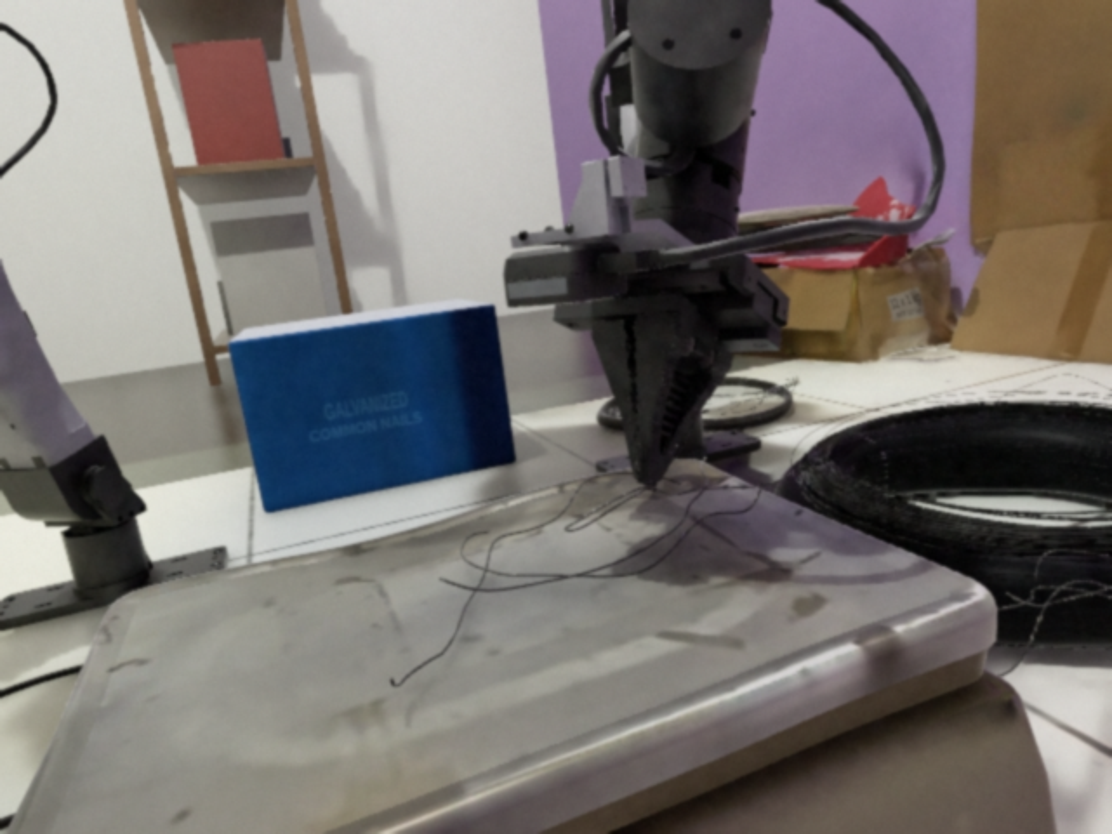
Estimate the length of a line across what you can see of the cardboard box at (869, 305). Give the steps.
True size ≈ 16.9 cm
Endpoints: (861, 267), (881, 357)
Size in pixels = √((881 − 861)² + (357 − 267)²) = 92 px
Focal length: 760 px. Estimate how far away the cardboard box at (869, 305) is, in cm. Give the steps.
Depth = focal length × true size / size in pixels = 760 × 16.9 / 92 = 139.6 cm
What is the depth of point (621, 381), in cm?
35.9
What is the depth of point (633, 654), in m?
0.27
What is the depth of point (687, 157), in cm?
35.8
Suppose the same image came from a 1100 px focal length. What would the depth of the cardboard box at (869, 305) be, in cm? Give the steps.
Depth = focal length × true size / size in pixels = 1100 × 16.9 / 92 = 202.1 cm
